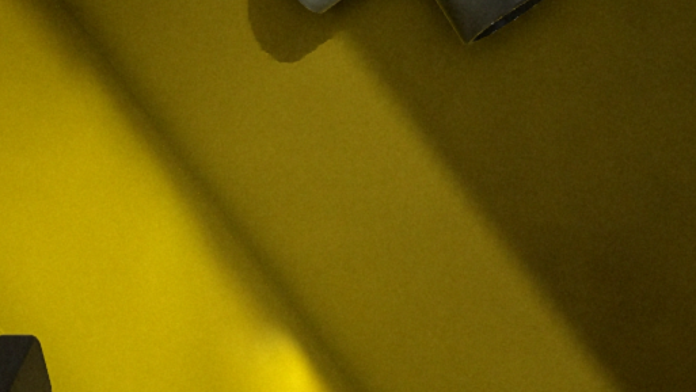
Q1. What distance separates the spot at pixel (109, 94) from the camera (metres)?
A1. Approximately 0.239 metres.

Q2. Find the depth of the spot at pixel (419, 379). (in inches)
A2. The depth is 9.4 inches.

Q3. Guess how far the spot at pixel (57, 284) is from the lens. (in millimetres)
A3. 183 millimetres, roughly.

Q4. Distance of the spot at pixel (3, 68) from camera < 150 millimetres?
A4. no

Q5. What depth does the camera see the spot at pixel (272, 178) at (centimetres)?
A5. About 24.2 centimetres.

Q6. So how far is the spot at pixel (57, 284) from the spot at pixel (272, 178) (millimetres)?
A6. Straight line: 69 millimetres.

